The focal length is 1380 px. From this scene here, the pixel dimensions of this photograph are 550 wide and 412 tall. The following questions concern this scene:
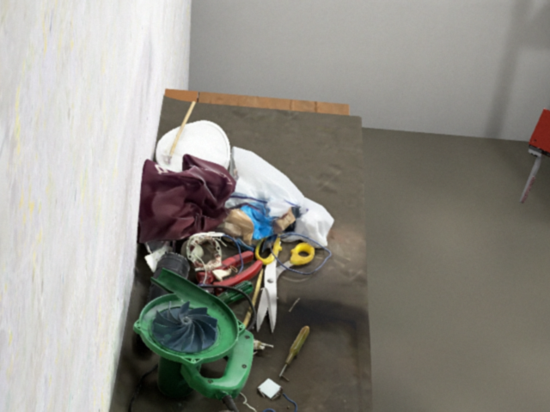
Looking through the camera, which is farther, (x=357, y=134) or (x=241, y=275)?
(x=357, y=134)

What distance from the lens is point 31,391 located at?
141.4 centimetres

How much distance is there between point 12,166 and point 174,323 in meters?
1.176

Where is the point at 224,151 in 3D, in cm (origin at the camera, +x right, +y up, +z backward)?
(-10.5, 11.4, -288.1)

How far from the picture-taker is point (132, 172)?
96.97 inches

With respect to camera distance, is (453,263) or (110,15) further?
(453,263)

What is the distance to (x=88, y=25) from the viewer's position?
5.497 feet

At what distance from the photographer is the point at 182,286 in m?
2.467

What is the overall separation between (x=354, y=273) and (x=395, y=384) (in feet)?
2.872

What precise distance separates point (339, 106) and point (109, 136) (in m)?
1.232

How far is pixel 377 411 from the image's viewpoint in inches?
135.67

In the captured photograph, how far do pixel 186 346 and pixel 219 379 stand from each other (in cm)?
8.2

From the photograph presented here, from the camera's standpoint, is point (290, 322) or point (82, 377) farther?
point (290, 322)

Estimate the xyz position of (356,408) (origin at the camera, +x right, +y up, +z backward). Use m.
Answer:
(0.143, -0.356, -2.431)

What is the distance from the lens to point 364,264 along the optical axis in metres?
2.747

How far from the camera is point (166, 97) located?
312.2 centimetres

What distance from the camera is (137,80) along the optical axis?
2.416 metres
